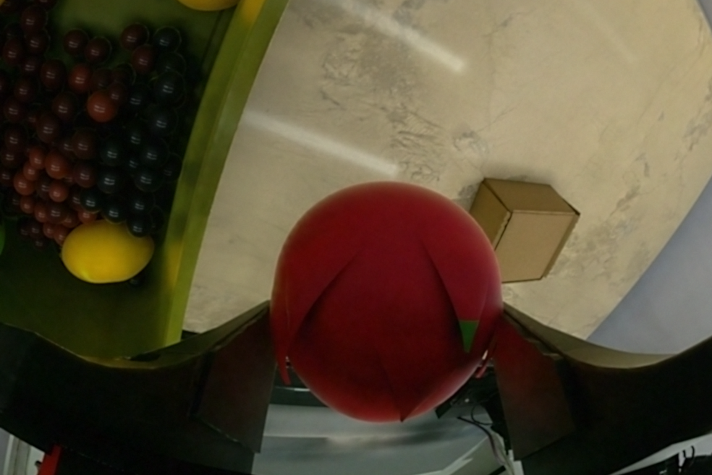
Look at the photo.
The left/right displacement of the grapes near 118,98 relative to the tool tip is 7 inches to the left.
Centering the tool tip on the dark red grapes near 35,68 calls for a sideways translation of 10 inches to the left.
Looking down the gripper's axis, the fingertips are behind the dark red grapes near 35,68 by 5 inches.
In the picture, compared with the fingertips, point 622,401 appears lower.
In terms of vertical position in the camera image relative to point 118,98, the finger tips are further down.
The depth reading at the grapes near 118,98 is 8 inches.
